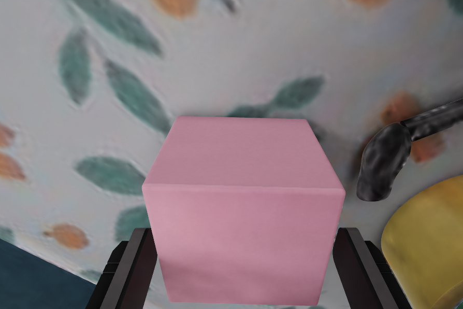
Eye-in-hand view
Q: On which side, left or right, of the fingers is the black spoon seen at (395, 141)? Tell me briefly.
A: Confirmed: right.
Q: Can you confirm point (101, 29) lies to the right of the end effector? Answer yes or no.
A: no
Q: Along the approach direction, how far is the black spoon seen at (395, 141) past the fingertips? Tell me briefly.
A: 0.8 in or so.
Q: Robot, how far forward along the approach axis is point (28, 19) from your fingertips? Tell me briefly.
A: It's 1.6 in.
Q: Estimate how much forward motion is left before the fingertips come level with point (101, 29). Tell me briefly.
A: Roughly 1.6 in.
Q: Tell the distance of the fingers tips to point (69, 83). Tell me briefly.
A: It's 4.5 in.
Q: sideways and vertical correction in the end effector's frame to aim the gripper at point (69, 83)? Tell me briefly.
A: You'd move 3.5 in to the left and 2.4 in up.
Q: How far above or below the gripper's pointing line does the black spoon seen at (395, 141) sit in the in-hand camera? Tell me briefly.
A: Looks like 1.5 in up.
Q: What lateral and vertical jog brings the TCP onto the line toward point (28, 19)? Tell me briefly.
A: Slide 3.8 in to the left and 3.5 in up.
